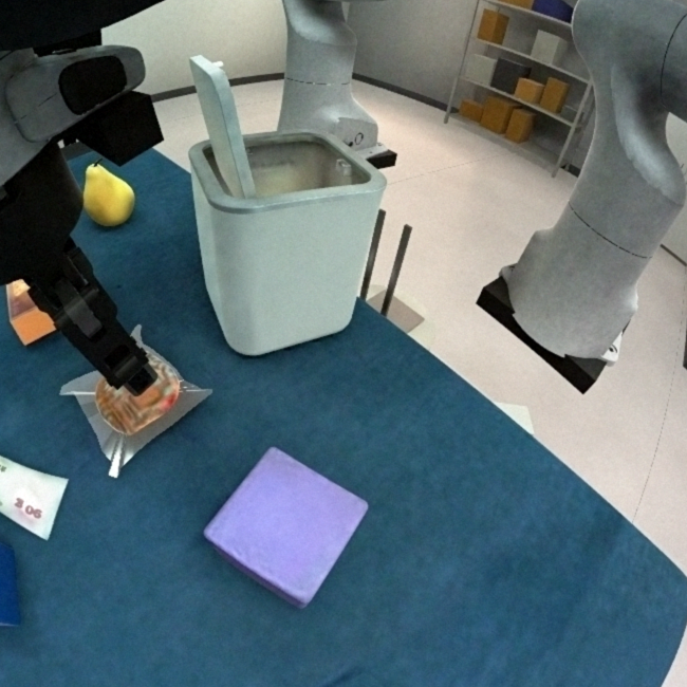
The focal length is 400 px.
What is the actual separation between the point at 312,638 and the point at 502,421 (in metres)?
0.254

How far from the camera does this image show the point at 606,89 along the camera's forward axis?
24.7cm

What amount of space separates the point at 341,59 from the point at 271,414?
52.3 centimetres

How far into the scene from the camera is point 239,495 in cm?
20.8

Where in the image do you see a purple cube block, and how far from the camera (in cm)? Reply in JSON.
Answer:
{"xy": [288, 506], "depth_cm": 20.8}

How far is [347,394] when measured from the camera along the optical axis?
0.351 metres

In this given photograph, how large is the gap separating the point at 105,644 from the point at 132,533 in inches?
3.53

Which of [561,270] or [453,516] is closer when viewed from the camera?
[453,516]

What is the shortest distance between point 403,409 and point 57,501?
30.7 cm

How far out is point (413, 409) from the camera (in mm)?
349

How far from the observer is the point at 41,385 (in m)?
0.305

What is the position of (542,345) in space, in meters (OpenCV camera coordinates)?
(0.219, 0.001, 0.399)

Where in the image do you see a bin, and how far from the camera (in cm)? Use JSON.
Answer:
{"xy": [253, 236], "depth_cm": 25.4}

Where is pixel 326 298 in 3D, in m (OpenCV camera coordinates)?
(-0.015, -0.039, 0.340)

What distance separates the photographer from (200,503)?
267mm

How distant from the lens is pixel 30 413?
283 millimetres

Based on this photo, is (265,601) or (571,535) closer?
(265,601)

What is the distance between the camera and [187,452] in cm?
29.2

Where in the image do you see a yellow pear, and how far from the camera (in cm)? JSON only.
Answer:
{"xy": [106, 200], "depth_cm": 43.3}

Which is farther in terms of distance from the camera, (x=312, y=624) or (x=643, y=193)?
(x=643, y=193)
